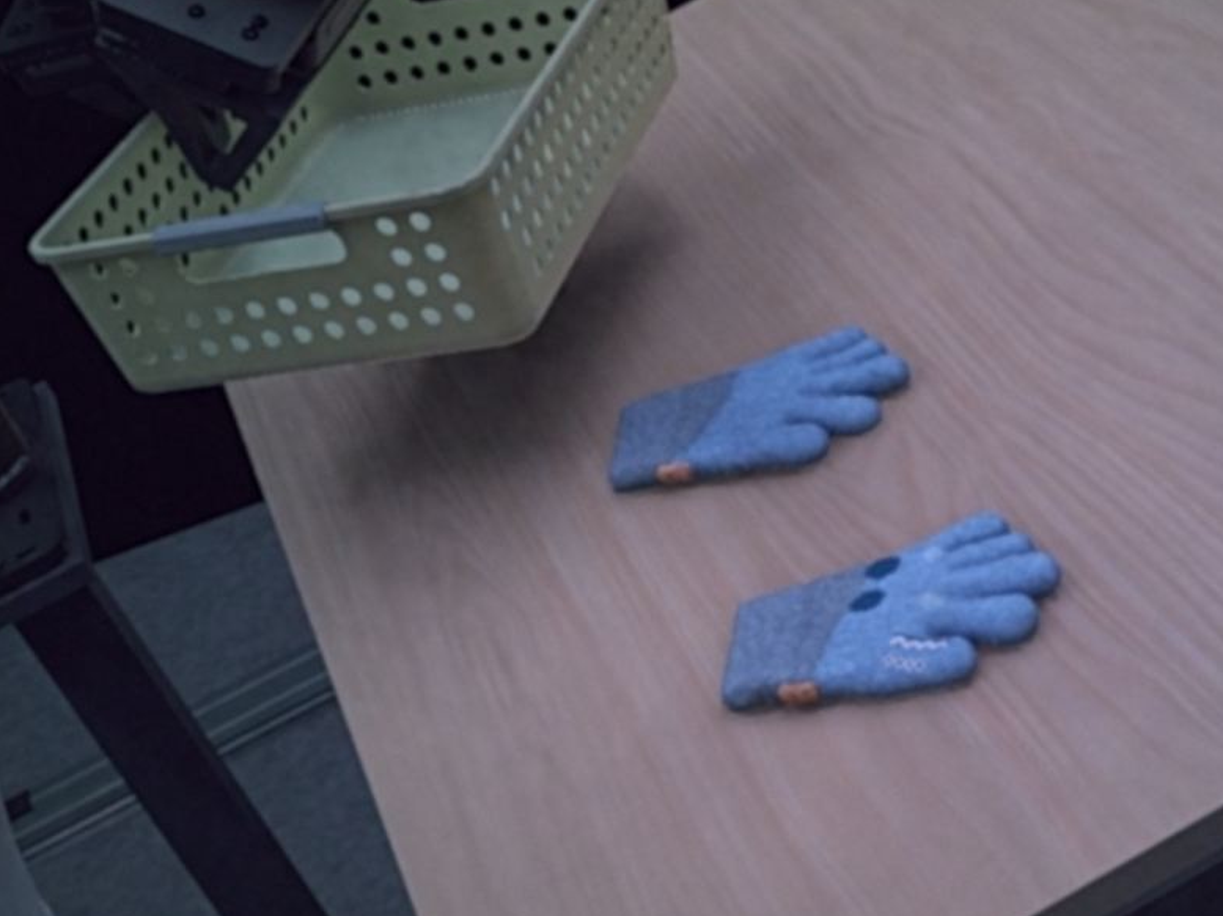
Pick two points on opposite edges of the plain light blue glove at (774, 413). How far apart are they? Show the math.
Real size: about 13.7 cm
Edge pixels: (608, 472), (908, 367)
Apparent size = sqrt((908 - 608)^2 + (472 - 367)^2) = 318 px
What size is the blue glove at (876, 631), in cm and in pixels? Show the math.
Real size: about 13.3 cm
Edge pixels: (721, 690), (1059, 564)
Apparent size = sqrt((1059 - 721)^2 + (690 - 564)^2) = 361 px
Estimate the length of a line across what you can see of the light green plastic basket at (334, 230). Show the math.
Real size: about 27.1 cm
Edge pixels: (64, 205), (658, 111)
Apparent size = sqrt((658 - 64)^2 + (205 - 111)^2) = 601 px
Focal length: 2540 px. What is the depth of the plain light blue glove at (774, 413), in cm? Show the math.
Distance from the camera = focal length * real size / apparent size = 2540 * 13.7 / 318 = 109.4 cm
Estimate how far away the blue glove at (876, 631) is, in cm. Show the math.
Distance from the camera = focal length * real size / apparent size = 2540 * 13.3 / 361 = 93.6 cm
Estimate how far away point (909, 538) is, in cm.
99.3
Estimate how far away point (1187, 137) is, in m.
1.161
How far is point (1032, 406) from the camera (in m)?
1.034
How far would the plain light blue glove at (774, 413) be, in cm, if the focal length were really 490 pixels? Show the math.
Distance from the camera = focal length * real size / apparent size = 490 * 13.7 / 318 = 21.1 cm
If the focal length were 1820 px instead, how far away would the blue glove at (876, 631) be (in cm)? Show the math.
Distance from the camera = focal length * real size / apparent size = 1820 * 13.3 / 361 = 67.1 cm
